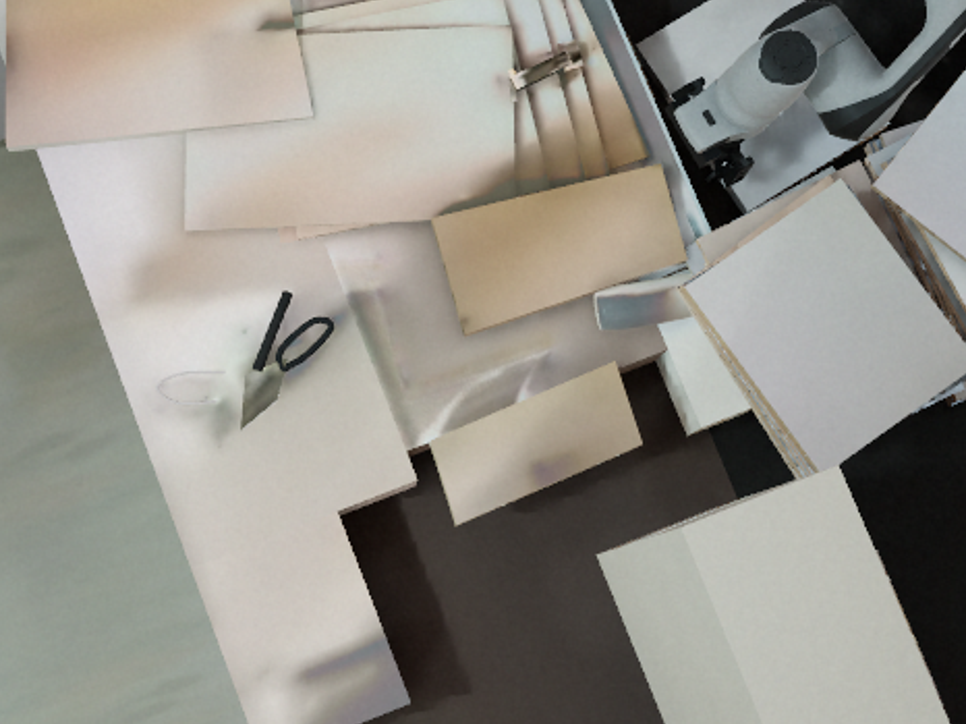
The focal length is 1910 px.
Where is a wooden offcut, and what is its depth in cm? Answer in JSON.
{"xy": [490, 245], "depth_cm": 249.7}
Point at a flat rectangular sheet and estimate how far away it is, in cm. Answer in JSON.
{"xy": [428, 100], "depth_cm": 253.7}
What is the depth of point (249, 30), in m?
2.548
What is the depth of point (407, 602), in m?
2.548
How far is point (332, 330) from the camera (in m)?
2.496
